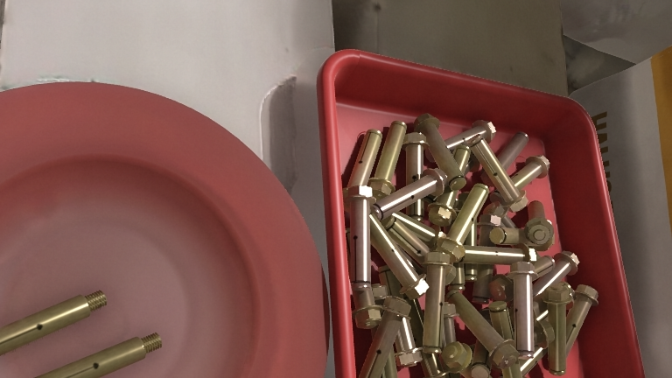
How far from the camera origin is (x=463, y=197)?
1.400 ft

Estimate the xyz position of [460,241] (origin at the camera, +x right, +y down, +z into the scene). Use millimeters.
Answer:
(77, 32, 393)

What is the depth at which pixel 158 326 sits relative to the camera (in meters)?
0.316

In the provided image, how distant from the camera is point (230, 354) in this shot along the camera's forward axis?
32.0cm

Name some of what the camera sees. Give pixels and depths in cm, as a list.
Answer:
- gold anchor bolt (81, 367): 28.4 cm

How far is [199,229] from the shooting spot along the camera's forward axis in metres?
0.332

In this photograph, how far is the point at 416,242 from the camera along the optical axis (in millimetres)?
389

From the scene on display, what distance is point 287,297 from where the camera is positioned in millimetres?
330

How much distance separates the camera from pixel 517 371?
0.389 metres

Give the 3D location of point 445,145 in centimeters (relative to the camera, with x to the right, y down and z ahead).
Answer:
(7.2, -2.8, 41.7)

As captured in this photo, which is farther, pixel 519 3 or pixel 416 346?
pixel 519 3

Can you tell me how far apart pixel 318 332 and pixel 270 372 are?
0.033 m

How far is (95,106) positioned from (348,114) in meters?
0.164

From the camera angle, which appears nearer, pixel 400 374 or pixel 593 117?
pixel 400 374

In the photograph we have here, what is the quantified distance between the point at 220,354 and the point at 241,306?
2.6cm

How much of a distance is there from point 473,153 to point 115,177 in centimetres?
23.6

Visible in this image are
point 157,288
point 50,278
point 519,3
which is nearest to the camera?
point 50,278

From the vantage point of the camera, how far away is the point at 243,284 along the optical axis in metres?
0.328
